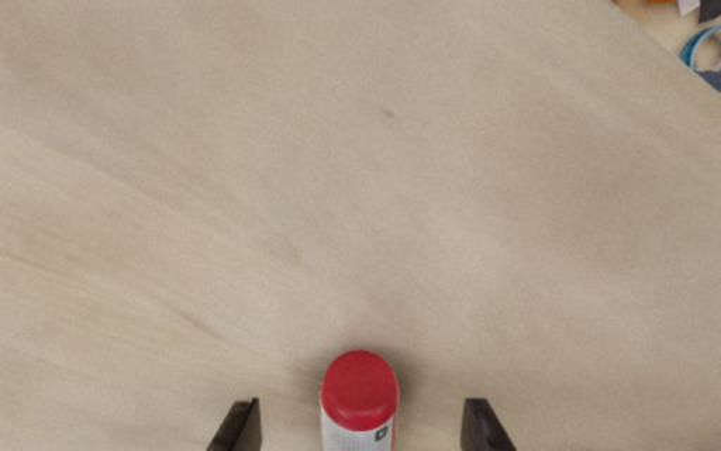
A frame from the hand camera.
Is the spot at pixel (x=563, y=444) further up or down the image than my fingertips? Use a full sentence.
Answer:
The spot at pixel (x=563, y=444) is further down in the image.
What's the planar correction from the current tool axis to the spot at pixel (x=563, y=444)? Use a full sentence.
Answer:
Aligning the claw with the spot at pixel (x=563, y=444) in the gripper's own frame takes 0.093 meters to the right and 0.040 meters down.
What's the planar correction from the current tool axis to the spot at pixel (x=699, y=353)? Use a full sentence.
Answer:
Aligning the claw with the spot at pixel (x=699, y=353) in the gripper's own frame takes 0.135 meters to the right and 0.012 meters up.
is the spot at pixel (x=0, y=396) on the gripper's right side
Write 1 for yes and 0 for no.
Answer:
0
